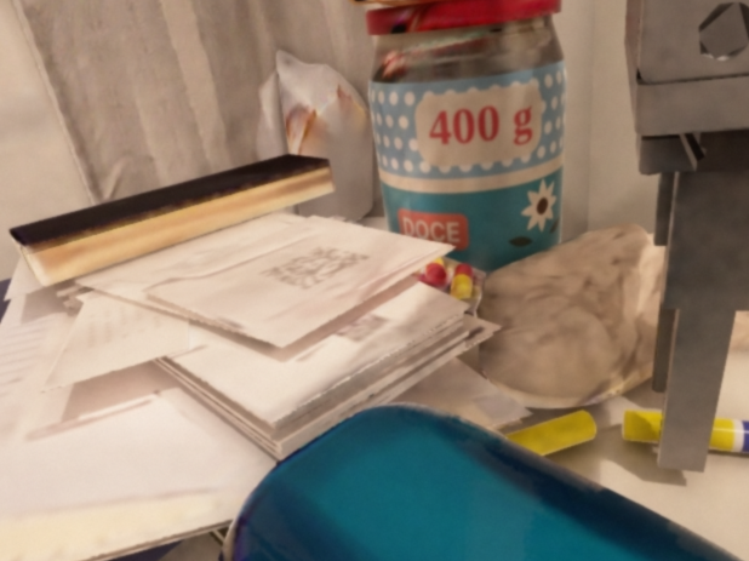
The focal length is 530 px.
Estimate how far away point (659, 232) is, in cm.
16.5
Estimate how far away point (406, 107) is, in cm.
23.1
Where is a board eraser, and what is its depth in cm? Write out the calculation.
Pixel: (89, 230)
Opposite edges: (22, 258), (333, 175)
Size in the image = sqrt((333 - 22)**2 + (258 - 175)**2) = 322 px
Physical size ~ 13.9 cm
Depth = focal length * physical size / size in the image = 530 * 13.9 / 322 = 22.9 cm
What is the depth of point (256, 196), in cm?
25.3
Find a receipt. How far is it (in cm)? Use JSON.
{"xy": [273, 270], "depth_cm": 18.4}
